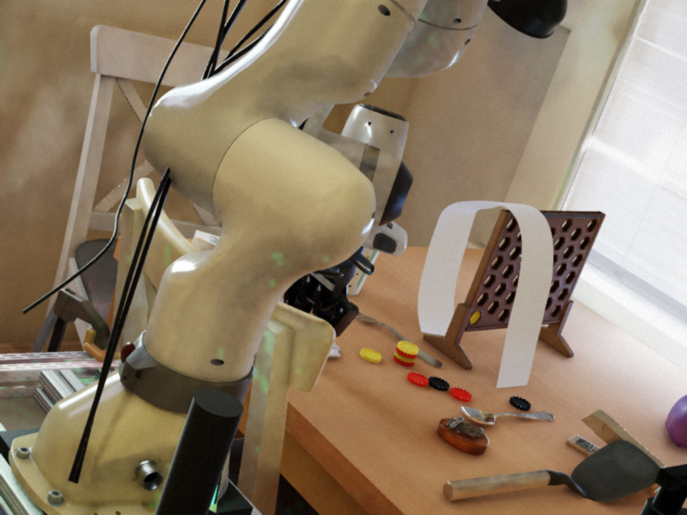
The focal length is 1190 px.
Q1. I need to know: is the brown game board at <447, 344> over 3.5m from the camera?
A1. No

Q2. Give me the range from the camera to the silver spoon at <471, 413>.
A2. 1.66m or so.

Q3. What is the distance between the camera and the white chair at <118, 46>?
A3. 2.39m, roughly.

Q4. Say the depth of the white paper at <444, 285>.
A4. The white paper at <444, 285> sits about 1.92m away.

